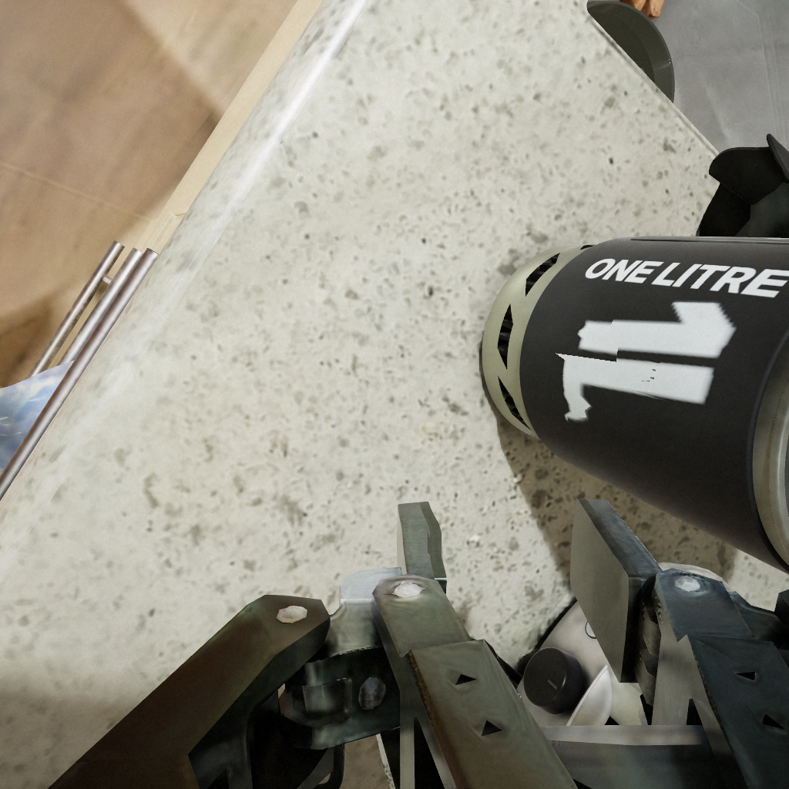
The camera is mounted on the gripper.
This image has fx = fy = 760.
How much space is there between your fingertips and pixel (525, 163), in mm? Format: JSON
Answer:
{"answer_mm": 227}
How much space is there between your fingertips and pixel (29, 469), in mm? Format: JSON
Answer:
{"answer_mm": 215}
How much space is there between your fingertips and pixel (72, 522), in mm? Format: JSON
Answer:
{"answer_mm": 203}
